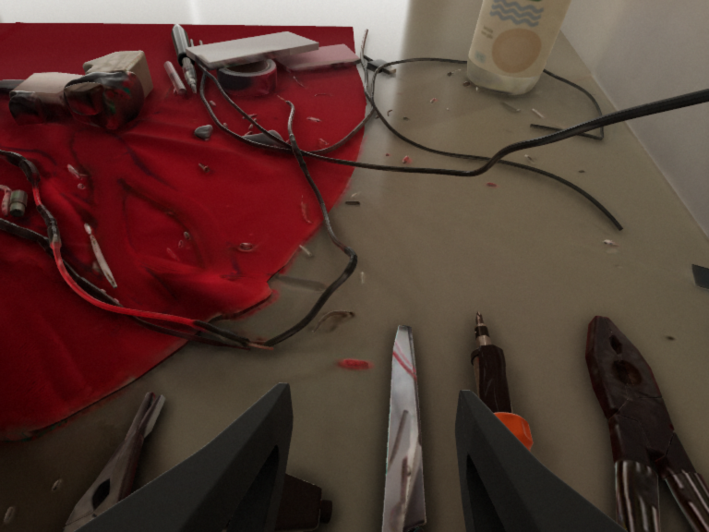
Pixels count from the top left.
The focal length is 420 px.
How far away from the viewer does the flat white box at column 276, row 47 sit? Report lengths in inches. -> 17
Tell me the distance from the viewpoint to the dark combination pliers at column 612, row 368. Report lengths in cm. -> 23
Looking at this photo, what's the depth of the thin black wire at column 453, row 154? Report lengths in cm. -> 38
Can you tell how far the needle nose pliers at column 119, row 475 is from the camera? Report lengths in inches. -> 7
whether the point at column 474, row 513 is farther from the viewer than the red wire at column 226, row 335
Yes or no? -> no
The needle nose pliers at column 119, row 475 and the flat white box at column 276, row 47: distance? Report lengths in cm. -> 42
